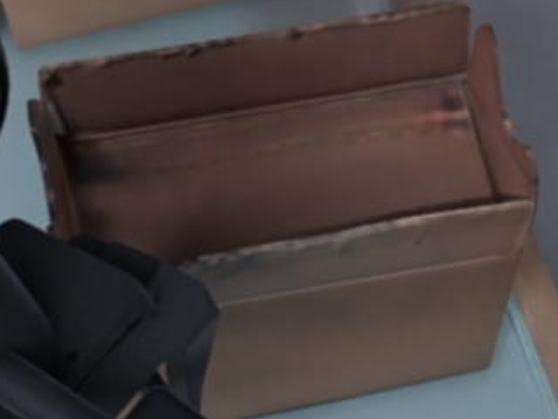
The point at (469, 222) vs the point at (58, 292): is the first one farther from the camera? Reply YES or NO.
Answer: YES
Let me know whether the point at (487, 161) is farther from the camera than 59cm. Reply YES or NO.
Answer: YES
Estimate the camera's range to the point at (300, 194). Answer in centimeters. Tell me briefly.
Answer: Estimated at 73.5cm.
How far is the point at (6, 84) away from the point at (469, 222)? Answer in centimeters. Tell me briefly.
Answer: I get 31.3cm.
